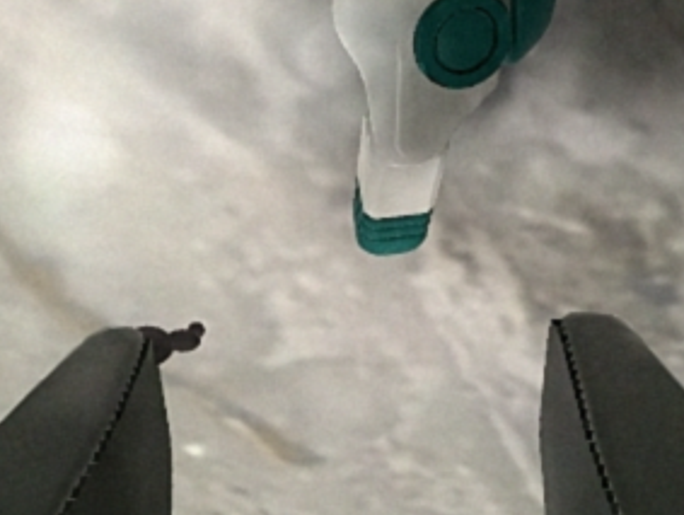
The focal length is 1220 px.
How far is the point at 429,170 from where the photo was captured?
9.1cm

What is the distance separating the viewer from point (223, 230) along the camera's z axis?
0.111 metres

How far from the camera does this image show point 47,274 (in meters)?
0.115

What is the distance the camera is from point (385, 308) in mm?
117

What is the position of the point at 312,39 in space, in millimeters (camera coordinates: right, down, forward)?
(-2, -18, 98)

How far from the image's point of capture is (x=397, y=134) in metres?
0.086

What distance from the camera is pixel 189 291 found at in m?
0.116

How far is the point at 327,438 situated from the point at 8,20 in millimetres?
55

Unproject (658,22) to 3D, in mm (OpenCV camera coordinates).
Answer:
(25, -19, 95)

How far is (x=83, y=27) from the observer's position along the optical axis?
0.098 meters

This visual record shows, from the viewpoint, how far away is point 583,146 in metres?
0.104

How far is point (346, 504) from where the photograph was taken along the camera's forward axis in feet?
0.447

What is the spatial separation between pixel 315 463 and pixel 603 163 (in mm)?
48

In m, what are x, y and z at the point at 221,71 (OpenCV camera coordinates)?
(-0.010, -0.015, 0.100)
